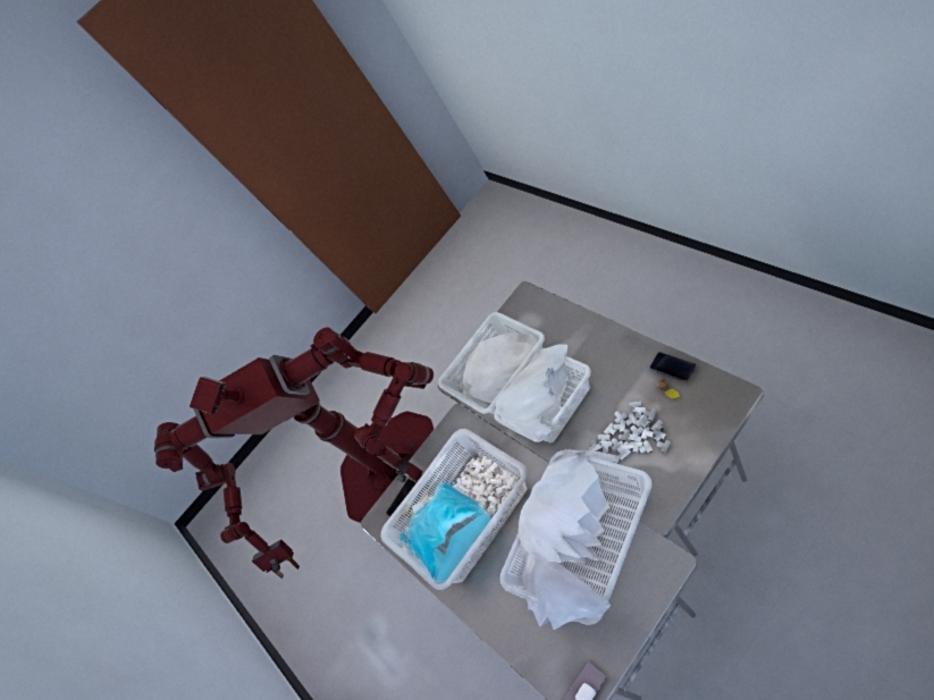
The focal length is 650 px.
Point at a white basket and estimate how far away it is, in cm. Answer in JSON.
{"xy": [402, 551], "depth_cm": 222.5}
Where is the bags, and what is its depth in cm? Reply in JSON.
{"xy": [557, 530], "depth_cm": 199.1}
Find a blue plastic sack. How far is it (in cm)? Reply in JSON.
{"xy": [426, 544], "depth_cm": 212.7}
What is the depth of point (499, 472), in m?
2.354
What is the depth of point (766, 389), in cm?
300.7
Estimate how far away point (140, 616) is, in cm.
268.2
